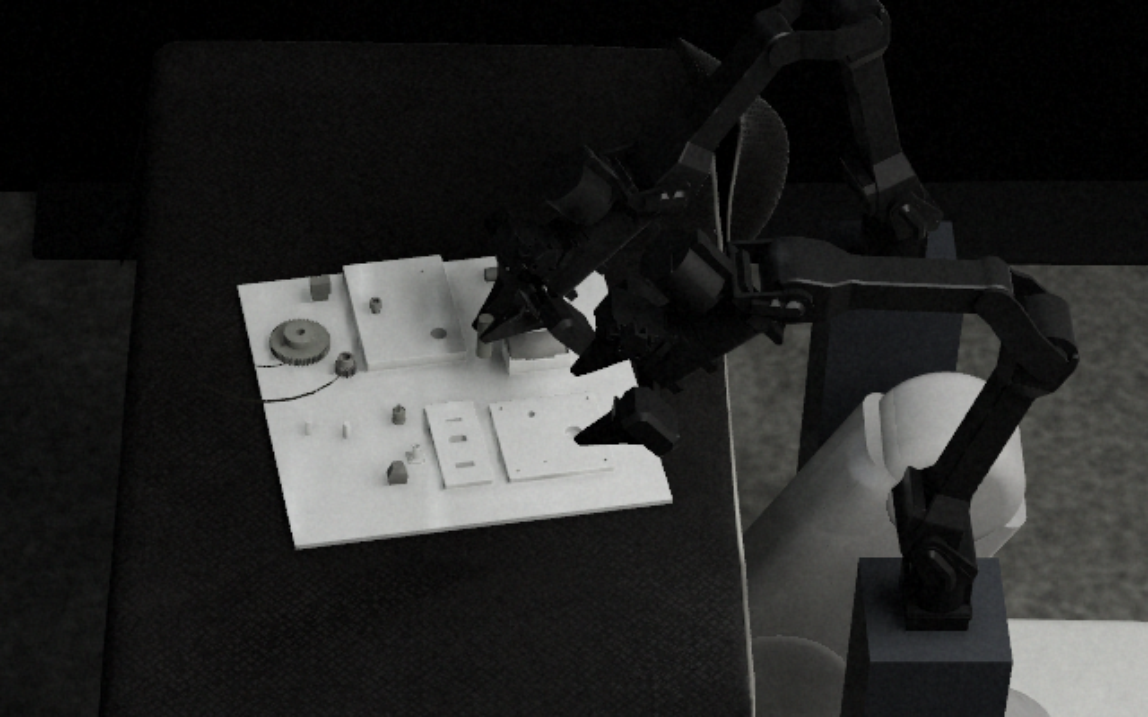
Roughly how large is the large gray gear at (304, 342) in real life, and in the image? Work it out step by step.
Physical span ≈ 6.3 cm
Edge pixels: (269, 342), (329, 342)
Span in pixels = 329 − 269 = 60 px
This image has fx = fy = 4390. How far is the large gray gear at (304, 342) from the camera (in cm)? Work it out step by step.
Depth = focal length × physical span / span in pixels = 4390 × 6.3 / 60 = 460.9 cm
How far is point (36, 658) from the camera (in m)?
5.289
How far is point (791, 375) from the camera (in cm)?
569.2
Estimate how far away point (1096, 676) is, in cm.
502.1
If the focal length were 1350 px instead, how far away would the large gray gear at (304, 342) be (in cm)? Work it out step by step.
Depth = focal length × physical span / span in pixels = 1350 × 6.3 / 60 = 141.8 cm
